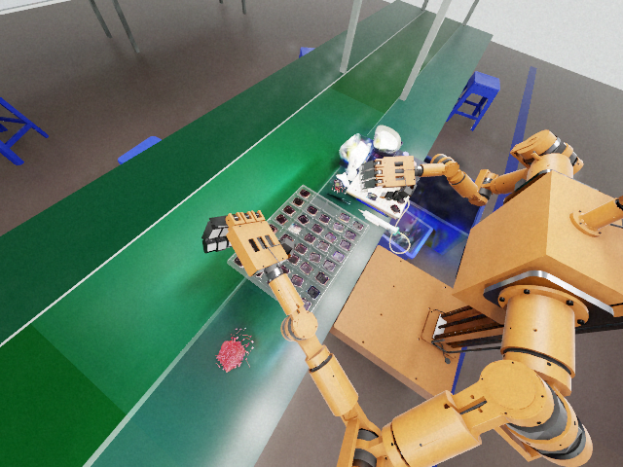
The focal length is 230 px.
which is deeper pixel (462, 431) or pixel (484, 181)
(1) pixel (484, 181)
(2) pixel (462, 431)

1

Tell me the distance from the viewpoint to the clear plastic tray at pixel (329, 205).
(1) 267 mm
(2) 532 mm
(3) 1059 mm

3

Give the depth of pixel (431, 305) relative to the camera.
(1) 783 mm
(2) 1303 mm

2

